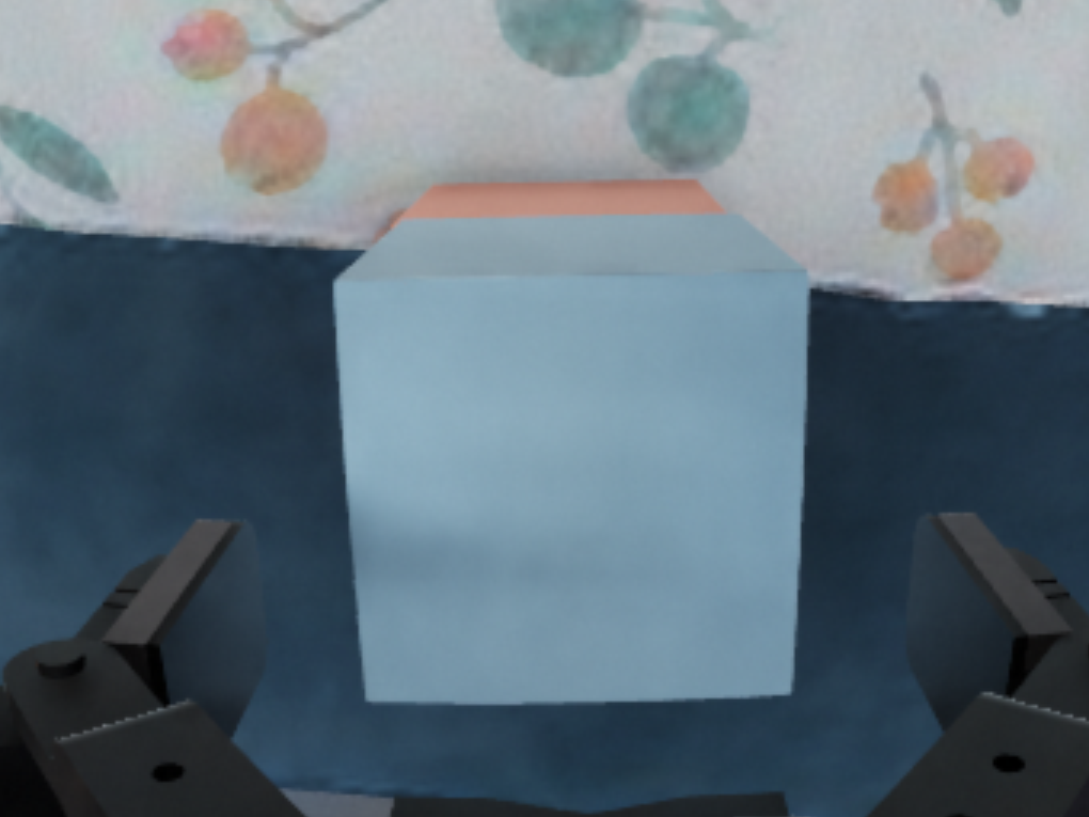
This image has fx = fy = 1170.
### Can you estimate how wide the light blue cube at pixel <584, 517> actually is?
about 2.7 inches

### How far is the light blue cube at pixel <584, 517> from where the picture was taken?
about 6.9 inches

